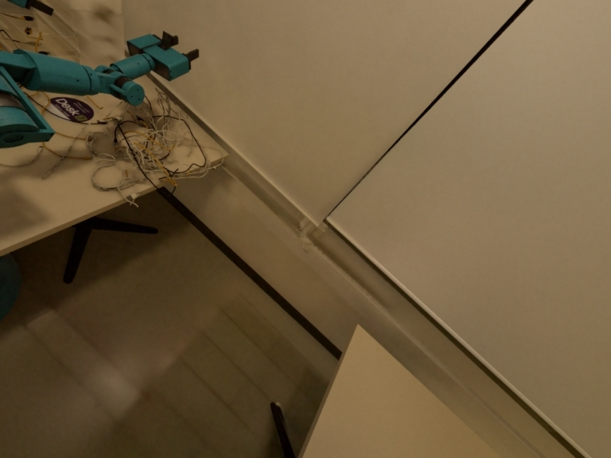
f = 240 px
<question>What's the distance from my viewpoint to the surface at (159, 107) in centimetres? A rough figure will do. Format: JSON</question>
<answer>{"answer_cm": 104}</answer>
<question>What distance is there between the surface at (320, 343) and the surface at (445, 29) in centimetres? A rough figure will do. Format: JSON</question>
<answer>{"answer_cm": 166}</answer>
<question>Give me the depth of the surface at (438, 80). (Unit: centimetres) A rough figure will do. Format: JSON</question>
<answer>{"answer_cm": 63}</answer>
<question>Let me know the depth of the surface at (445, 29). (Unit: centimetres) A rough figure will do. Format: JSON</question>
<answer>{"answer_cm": 57}</answer>
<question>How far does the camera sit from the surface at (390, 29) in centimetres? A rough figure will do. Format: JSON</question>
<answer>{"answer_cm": 62}</answer>
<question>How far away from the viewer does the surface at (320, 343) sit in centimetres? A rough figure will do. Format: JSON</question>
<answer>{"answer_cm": 165}</answer>
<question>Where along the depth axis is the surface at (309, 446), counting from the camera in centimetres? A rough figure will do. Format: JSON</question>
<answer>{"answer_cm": 67}</answer>
